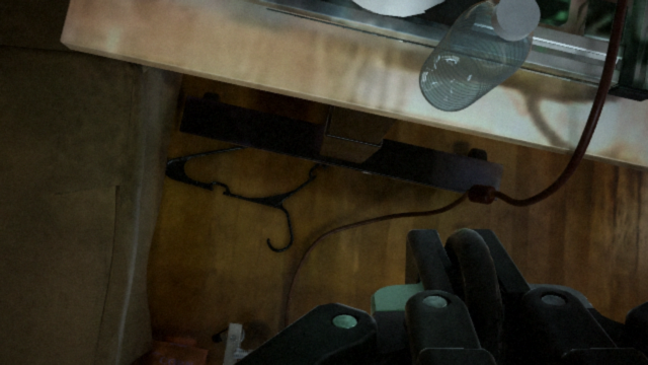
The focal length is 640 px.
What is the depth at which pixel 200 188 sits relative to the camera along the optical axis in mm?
1338

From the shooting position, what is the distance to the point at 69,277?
0.876m

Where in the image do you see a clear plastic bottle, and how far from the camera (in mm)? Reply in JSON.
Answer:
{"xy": [476, 44], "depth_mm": 459}

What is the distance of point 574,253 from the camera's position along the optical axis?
1.360 meters

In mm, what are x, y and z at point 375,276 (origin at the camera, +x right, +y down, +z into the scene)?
(106, 195, 1339)

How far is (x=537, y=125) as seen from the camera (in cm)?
62.9

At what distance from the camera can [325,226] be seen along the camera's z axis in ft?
4.406

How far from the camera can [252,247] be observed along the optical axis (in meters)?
1.333

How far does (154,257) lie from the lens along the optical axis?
52.12 inches

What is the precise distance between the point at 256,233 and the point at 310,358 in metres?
1.238

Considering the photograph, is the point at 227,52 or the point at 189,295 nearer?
the point at 227,52

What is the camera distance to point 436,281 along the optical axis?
0.457 feet

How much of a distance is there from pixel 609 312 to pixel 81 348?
1047 mm

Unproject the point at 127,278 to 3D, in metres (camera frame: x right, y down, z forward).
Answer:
(-0.285, 0.139, 0.933)

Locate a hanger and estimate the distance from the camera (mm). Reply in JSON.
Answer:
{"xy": [178, 175], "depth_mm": 1333}

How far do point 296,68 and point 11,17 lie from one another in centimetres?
51.3

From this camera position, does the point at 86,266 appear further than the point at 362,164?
No

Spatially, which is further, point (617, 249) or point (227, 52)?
point (617, 249)

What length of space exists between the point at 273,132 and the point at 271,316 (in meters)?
0.382
